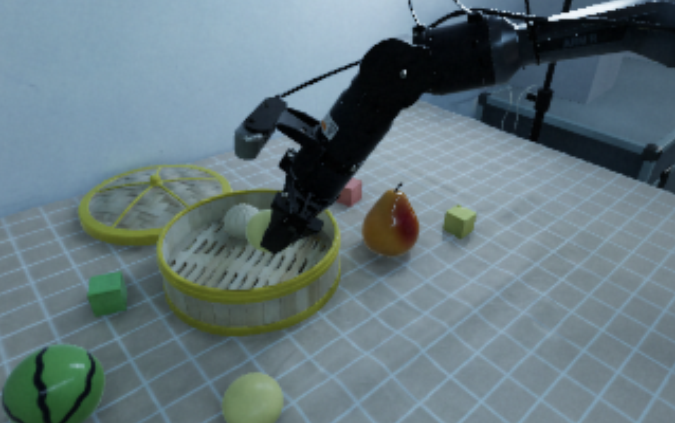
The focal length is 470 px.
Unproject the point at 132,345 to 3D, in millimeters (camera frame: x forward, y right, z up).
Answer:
(527, -219, -144)

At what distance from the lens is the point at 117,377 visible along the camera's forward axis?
493 millimetres

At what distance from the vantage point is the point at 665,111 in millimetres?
1309

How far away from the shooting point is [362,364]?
495 mm

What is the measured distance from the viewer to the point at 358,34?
1.02 metres

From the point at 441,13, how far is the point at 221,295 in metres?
0.95

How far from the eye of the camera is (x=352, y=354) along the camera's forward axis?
0.51 metres

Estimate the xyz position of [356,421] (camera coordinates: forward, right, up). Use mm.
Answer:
(449, 19, -199)

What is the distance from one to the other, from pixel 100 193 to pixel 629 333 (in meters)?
0.76

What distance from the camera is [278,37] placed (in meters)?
0.90

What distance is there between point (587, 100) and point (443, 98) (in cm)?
43.4

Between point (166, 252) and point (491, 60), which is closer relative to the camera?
point (491, 60)

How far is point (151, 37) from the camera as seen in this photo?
2.477 ft

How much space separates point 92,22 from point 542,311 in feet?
2.41

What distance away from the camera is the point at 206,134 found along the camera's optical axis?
88.9cm

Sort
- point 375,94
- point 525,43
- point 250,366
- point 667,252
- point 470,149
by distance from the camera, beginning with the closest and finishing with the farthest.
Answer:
point 525,43 → point 375,94 → point 250,366 → point 667,252 → point 470,149

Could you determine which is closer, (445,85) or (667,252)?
(445,85)
